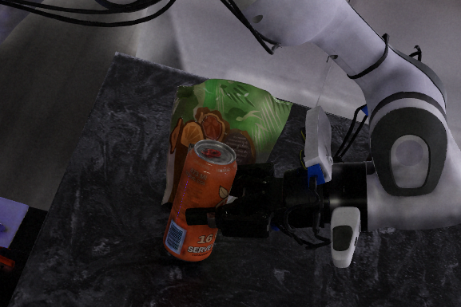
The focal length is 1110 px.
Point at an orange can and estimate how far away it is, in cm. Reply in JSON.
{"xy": [180, 240], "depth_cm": 142.8}
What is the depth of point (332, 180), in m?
1.363
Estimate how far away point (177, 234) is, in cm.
142.6
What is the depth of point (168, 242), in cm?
144.2
